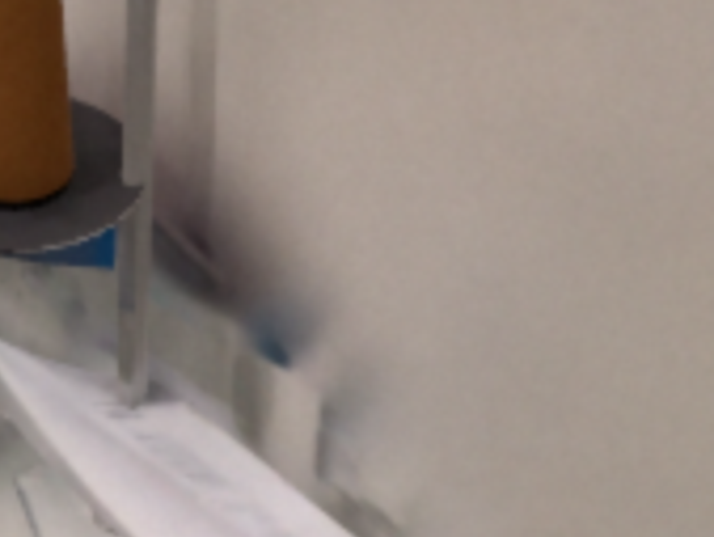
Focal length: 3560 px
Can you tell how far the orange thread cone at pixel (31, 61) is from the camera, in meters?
Approx. 1.63 meters

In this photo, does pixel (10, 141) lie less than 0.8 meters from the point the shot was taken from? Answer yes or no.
No

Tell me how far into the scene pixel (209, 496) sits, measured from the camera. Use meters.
Approx. 1.76 meters

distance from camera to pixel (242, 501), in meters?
Approx. 1.76 meters

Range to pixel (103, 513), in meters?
Approx. 1.76 meters

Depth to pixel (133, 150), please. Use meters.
Approx. 1.69 meters

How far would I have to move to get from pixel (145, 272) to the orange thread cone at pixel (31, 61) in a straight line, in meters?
Approx. 0.15 meters

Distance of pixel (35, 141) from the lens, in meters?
Approx. 1.66 meters

